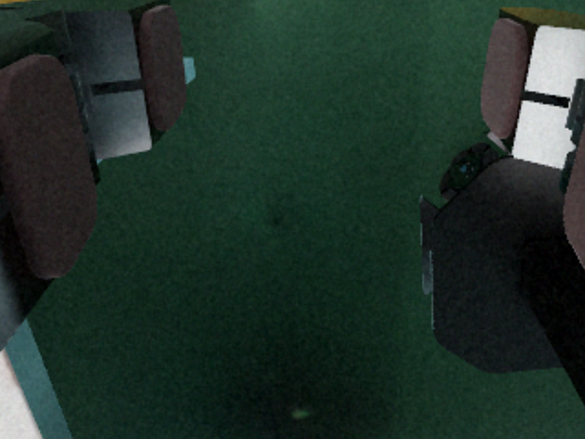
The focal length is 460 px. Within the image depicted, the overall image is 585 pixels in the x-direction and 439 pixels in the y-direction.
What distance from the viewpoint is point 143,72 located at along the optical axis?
11.3cm

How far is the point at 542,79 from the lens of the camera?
10.0 centimetres

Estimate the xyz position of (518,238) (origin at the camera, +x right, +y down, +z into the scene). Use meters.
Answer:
(0.425, 0.034, 0.815)

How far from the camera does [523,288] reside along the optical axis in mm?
858

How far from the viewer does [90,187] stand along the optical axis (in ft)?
0.275

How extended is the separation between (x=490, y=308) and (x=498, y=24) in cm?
89.0

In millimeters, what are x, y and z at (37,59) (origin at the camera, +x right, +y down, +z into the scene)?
(-33, -22, 67)

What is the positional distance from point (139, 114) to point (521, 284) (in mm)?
898

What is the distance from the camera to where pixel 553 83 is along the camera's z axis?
0.323 ft

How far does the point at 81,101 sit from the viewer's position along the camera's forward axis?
0.104 meters

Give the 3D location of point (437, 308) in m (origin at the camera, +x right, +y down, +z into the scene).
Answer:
(0.300, 0.173, 0.916)

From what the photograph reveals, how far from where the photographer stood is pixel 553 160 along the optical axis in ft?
0.348

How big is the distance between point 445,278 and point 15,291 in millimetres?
884

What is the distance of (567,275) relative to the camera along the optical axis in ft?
2.428

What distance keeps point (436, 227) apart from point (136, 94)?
0.770 meters

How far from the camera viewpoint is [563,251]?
792mm
